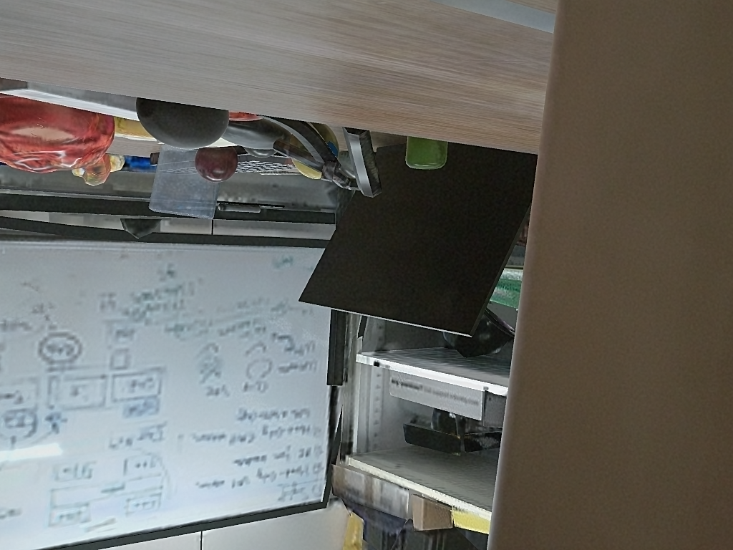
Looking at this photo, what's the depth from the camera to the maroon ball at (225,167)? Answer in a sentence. The depth of the maroon ball at (225,167) is 99.1 cm.
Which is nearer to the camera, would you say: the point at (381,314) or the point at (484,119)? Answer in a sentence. In the comparison between the point at (381,314) and the point at (484,119), the closer to the camera is the point at (484,119).
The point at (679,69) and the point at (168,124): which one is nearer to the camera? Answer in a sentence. Between the point at (168,124) and the point at (679,69), the nearer to the camera turns out to be the point at (679,69).
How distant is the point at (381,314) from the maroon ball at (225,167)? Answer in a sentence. From the maroon ball at (225,167) to the point at (381,314) it is 29.8 cm.
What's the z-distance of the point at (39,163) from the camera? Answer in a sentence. The scene depth at the point at (39,163) is 67.0 cm.
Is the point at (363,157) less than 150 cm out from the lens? yep
